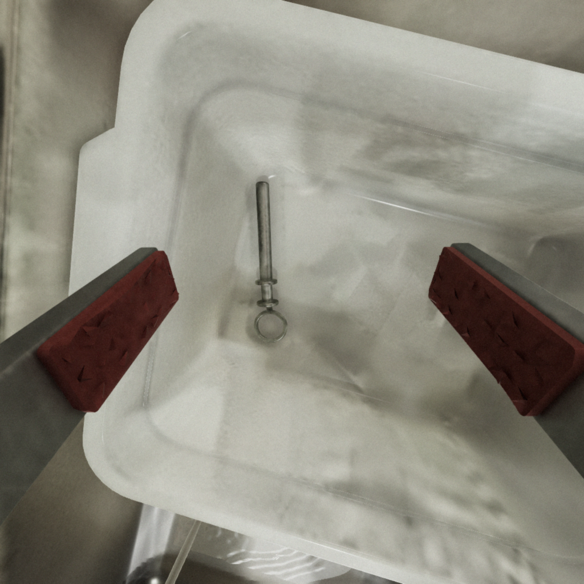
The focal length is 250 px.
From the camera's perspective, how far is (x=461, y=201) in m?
0.160

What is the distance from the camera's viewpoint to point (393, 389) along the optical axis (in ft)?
0.731

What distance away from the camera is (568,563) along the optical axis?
0.445 feet

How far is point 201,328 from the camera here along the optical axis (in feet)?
0.594

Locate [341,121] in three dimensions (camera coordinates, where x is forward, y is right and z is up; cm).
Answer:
(11.0, 2.2, 7.5)

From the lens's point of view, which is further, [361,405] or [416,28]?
[361,405]

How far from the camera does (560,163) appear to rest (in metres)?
0.100

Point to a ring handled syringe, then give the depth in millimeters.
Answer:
(268, 303), 202 millimeters

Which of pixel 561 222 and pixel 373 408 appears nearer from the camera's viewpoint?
pixel 561 222

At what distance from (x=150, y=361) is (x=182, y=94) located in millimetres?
125

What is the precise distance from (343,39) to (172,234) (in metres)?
0.098

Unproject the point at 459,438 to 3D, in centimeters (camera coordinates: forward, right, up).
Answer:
(20.6, 13.8, -12.0)

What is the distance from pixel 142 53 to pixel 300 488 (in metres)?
0.203

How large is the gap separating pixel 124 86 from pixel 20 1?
0.030m

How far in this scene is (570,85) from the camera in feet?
0.249

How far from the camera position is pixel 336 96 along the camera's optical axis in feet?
0.323

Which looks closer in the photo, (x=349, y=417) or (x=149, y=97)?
(x=149, y=97)

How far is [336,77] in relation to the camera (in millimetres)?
89
